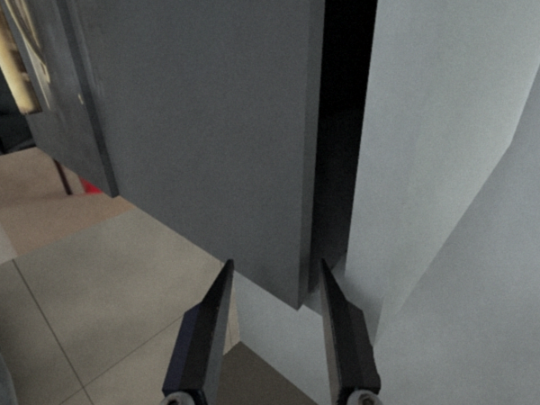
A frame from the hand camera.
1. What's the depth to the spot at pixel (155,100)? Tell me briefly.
Estimated at 17.3 cm.
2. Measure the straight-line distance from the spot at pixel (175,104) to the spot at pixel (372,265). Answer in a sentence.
It's about 12.1 cm.
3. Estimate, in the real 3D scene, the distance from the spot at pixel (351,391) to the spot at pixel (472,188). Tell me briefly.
Just about 21.6 cm.
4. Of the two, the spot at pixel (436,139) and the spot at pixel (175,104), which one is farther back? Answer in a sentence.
The more distant is the spot at pixel (175,104).
